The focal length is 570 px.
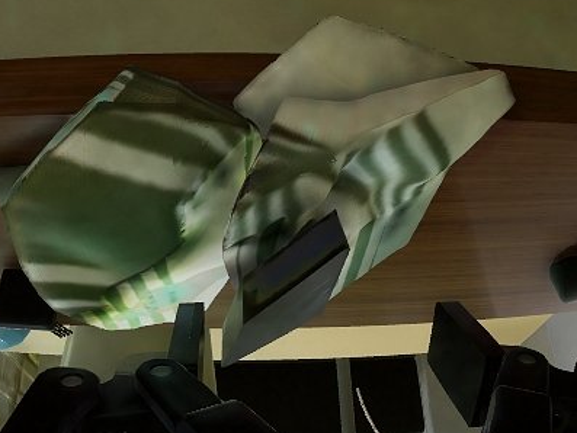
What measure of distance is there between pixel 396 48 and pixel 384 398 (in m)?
1.150

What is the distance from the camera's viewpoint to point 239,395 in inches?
49.23

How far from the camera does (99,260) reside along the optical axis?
0.774 feet

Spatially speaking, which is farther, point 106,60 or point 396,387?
point 396,387

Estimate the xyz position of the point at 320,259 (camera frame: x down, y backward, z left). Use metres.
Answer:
(0.015, -0.200, -0.011)

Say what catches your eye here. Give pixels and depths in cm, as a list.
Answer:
- dark rectangular block (567, 285): 37.9 cm
- green striped towel (358, 85): 24.2 cm

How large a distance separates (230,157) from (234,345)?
0.256 feet

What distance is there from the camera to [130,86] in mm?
205

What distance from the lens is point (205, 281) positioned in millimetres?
293

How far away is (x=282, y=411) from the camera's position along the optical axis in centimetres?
123.8

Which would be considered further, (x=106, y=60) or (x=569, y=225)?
(x=569, y=225)

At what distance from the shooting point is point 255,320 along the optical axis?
19.8cm

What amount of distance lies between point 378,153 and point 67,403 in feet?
0.554

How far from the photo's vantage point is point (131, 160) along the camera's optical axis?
19.9 cm

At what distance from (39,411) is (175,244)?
0.485 feet

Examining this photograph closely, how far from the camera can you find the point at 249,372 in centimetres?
128.5

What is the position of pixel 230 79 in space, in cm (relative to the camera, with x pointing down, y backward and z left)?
(-6.3, -25.4, 2.6)

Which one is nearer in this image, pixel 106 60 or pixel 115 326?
pixel 106 60
